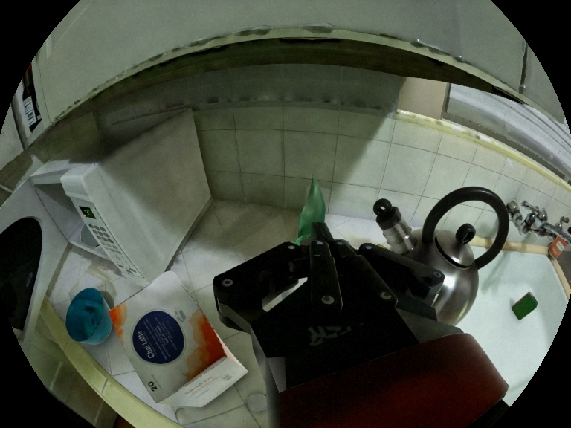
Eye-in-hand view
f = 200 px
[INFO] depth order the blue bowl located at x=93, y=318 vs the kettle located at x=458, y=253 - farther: The blue bowl.
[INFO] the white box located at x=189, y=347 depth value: 17 centimeters.
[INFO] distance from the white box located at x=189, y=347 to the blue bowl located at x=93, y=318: 31 centimeters.
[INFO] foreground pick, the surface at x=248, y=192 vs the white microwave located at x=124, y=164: The white microwave located at x=124, y=164.
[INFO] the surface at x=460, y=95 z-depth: 25 centimeters.
